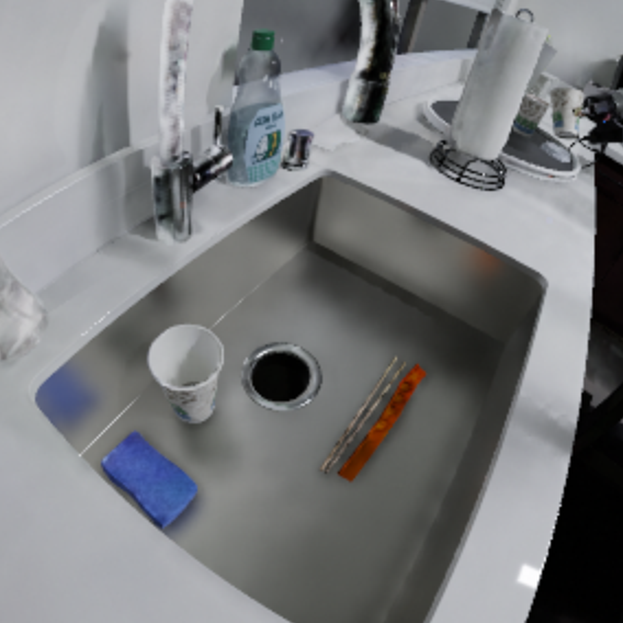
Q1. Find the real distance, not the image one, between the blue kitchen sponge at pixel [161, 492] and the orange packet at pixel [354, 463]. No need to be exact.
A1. ~10 inches

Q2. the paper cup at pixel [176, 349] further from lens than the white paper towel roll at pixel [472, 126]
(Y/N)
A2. N

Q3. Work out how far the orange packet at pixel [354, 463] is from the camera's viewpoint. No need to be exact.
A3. ~20 inches

